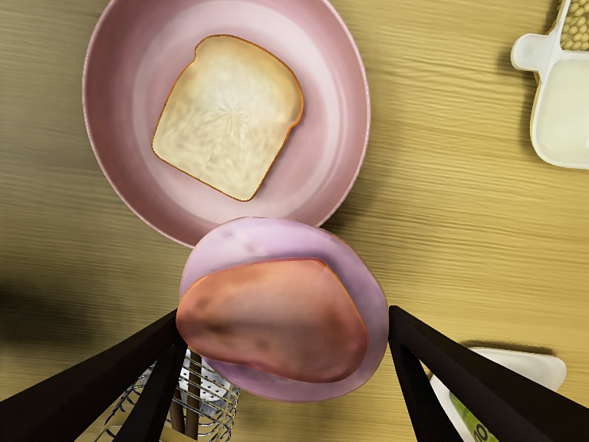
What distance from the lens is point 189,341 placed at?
0.328 ft

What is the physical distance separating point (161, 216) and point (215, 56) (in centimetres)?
13.1

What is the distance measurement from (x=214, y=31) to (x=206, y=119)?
2.50 inches

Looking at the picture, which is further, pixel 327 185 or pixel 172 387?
pixel 327 185

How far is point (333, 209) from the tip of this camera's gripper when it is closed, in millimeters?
111

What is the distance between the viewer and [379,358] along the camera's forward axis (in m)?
0.12

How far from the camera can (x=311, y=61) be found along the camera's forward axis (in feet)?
0.66

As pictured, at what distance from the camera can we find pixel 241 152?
0.21 meters

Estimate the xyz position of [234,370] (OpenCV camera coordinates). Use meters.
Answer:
(-0.026, 0.065, 0.115)

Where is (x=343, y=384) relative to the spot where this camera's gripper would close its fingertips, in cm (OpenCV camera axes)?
(2.6, 3.5, 1.0)

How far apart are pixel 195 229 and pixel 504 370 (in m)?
0.22

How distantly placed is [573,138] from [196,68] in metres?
0.31

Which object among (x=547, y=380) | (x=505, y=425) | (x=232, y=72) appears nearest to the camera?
(x=505, y=425)

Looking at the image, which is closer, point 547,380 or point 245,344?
point 245,344

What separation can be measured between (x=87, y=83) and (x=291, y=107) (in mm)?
140

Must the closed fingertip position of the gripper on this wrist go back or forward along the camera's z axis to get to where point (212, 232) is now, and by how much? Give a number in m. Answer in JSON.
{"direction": "back", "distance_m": 0.022}

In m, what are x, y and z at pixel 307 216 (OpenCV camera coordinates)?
(0.012, -0.004, 0.228)

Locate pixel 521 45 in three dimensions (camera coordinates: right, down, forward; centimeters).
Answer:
(15.5, -12.0, 17.9)

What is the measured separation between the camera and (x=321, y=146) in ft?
0.72

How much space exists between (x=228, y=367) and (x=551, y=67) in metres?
0.29

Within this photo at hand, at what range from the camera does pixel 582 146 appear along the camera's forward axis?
22.2 centimetres

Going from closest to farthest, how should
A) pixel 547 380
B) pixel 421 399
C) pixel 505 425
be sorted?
pixel 505 425 < pixel 421 399 < pixel 547 380

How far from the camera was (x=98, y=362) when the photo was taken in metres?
0.07

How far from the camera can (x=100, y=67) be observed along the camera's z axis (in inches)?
7.20

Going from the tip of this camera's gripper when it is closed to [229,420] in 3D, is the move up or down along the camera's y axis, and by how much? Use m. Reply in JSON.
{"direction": "down", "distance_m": 0.150}

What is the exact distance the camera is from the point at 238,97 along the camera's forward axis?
19.4 cm
